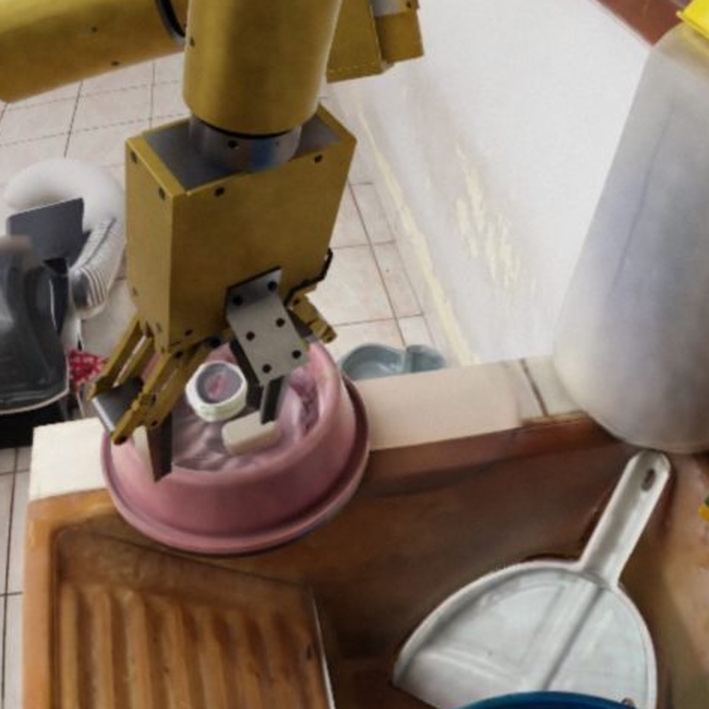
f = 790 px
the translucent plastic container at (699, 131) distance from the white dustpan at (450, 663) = 53 cm
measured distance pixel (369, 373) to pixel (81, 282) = 77 cm
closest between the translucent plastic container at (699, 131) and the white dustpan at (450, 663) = the translucent plastic container
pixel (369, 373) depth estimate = 187 cm
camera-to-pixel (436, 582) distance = 69 cm
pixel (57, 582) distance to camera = 52 cm
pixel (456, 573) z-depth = 69 cm
